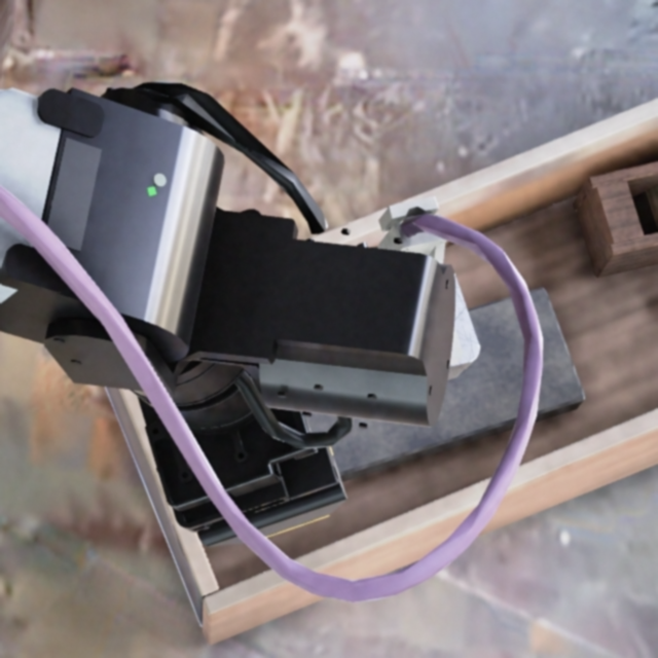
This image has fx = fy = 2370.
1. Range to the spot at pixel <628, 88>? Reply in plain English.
The distance between the lens and the spot at pixel <628, 88> is 46.7 inches.
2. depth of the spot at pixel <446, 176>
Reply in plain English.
From the lens, the spot at pixel <446, 176> is about 45.8 inches away.
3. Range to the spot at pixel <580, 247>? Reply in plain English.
The spot at pixel <580, 247> is at a depth of 45.3 inches.
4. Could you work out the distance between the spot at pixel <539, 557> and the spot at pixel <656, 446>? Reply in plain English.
A straight line from the spot at pixel <539, 557> to the spot at pixel <656, 446> would be 3.0 inches long.
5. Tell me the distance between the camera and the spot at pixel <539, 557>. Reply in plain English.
Seen from the camera, the spot at pixel <539, 557> lies at a depth of 43.9 inches.
